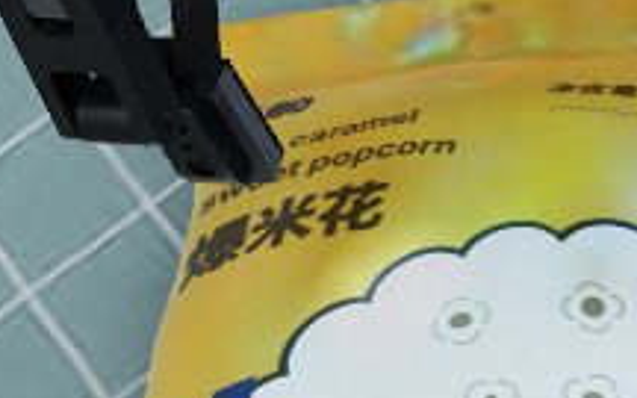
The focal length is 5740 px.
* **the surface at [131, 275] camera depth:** 1.47 metres.
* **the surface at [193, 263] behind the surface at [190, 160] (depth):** 0.19 metres.
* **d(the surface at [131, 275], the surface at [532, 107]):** 0.13 metres.
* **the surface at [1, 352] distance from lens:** 1.48 metres.
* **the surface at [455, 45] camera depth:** 1.45 metres.
